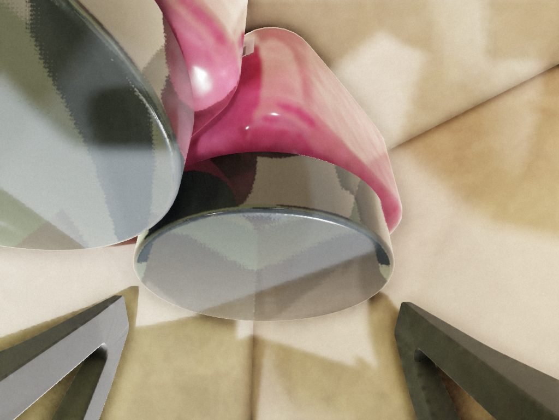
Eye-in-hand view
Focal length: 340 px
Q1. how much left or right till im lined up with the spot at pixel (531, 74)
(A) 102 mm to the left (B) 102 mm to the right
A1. (B)

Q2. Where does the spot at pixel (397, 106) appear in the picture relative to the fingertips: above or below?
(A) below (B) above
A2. (B)

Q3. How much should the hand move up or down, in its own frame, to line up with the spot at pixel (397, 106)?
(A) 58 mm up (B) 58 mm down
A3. (A)

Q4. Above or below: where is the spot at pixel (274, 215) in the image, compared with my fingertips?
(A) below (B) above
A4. (B)

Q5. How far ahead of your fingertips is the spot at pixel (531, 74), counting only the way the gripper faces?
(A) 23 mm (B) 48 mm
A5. (B)

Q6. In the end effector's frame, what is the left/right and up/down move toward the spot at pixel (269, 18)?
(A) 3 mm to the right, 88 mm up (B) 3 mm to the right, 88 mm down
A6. (A)

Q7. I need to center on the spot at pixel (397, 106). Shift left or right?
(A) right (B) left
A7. (A)

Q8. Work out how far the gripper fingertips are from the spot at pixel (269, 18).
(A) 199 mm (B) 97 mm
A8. (B)

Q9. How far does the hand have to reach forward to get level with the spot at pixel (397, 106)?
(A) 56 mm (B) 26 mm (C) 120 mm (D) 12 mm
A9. (A)

